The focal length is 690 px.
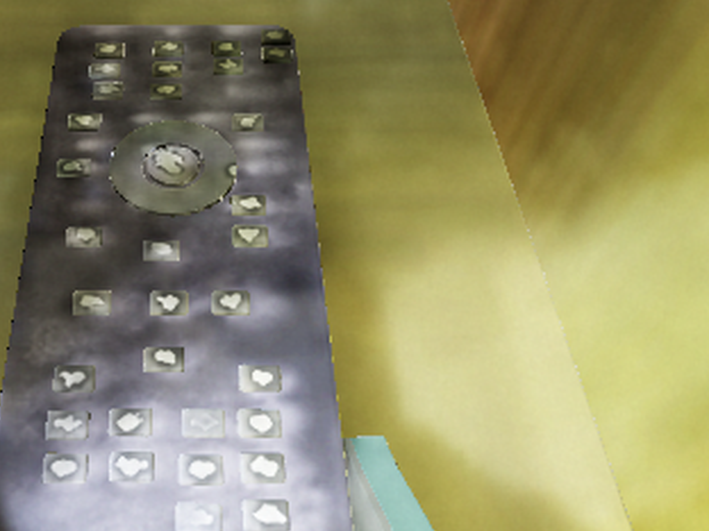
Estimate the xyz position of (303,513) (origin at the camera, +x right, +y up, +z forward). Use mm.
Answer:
(-8, -39, 104)

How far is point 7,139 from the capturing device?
0.619 feet

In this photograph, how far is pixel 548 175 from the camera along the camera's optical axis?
19.3cm

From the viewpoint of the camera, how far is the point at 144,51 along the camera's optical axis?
0.16 metres

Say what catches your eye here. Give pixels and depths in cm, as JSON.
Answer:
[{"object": "remote control", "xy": [180, 407], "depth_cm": 11.0}]

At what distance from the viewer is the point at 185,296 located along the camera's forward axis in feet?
0.40

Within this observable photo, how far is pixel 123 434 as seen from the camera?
0.10 m

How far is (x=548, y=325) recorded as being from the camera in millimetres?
183

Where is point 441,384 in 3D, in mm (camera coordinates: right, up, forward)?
(18, -29, 166)

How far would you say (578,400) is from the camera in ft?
0.56

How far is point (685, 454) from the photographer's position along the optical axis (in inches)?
5.61
